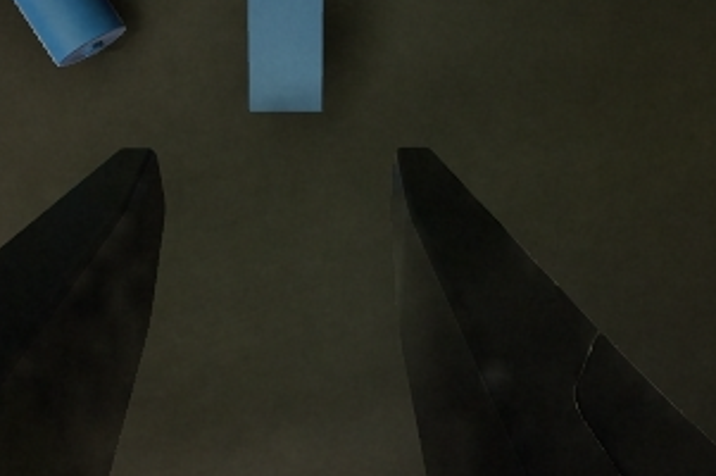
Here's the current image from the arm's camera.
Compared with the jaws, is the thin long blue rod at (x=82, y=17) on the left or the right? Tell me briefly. Going by the photo, left.
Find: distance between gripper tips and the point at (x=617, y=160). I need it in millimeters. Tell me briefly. Close to 87 millimeters.
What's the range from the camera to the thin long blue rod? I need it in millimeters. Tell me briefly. I'd say 127 millimeters.
